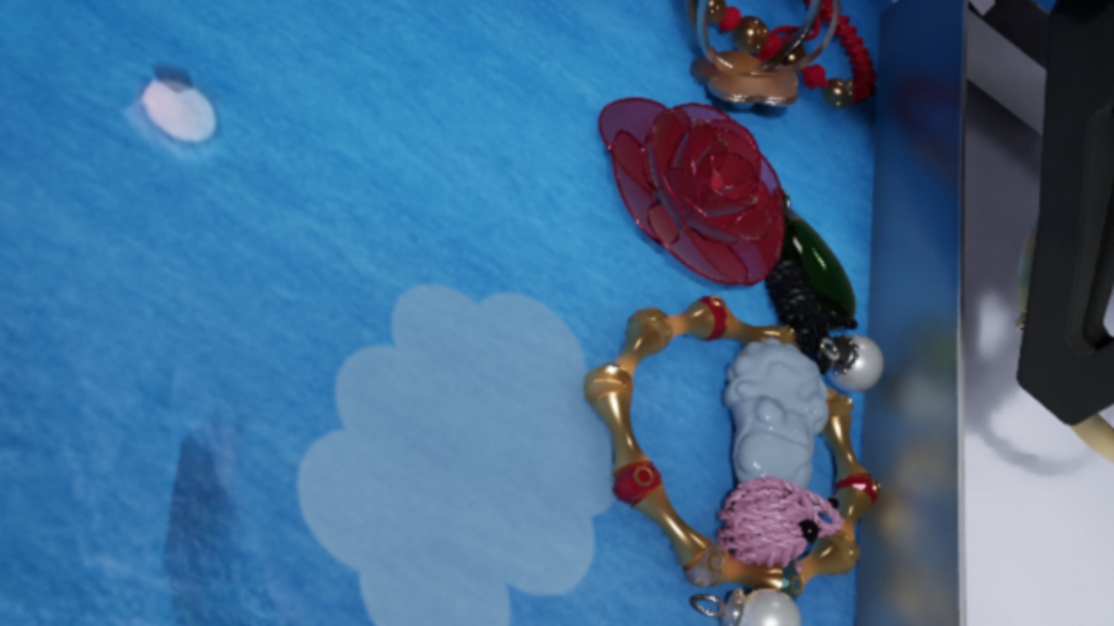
Can u tell how long the red rose @ 678,176 is
[m] Return JSON. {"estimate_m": 0.050}
Please report the distance between the lens and the red rose @ 678,176. [m] Return JSON. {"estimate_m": 0.365}
Which one is closer to the lens, the pale carved pendant @ 767,458 or the rose gold flower ornament, in this image? Return JSON. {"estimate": "pale carved pendant"}
Distance, the rose gold flower ornament @ 745,87 to the green pendant @ 802,277 (m)? Return JSON. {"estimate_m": 0.052}
